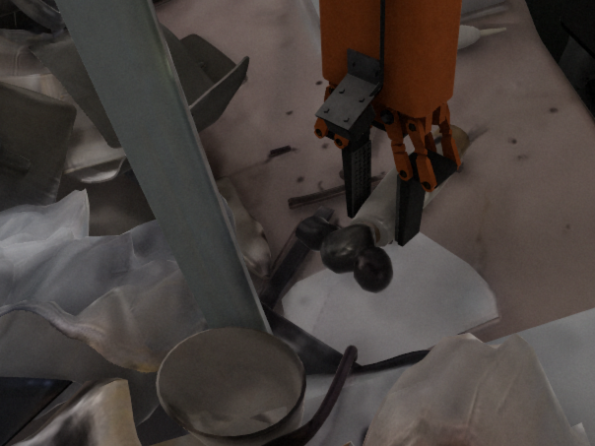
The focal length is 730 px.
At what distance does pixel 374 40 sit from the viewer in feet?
1.410

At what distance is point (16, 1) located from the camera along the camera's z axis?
0.747 m

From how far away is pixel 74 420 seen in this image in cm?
43.7

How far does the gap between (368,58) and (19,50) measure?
0.492 m

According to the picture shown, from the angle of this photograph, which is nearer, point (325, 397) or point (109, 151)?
point (325, 397)

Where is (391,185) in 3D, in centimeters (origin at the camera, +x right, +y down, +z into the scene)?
(7.0, -2.8, 54.5)

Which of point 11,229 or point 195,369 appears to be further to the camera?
point 11,229

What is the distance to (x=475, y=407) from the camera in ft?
1.175

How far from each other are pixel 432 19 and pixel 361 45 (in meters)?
0.054

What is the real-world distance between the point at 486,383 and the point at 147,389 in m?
0.218

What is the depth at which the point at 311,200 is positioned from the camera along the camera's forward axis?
0.636 metres

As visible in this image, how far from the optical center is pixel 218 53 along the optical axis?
0.809 metres

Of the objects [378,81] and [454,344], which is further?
[378,81]

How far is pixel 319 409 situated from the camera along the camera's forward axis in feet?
1.471

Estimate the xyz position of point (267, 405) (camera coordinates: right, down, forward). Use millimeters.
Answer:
(-19, 118, 471)

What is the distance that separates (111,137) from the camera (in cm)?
64.2

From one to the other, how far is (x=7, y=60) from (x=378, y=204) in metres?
0.459
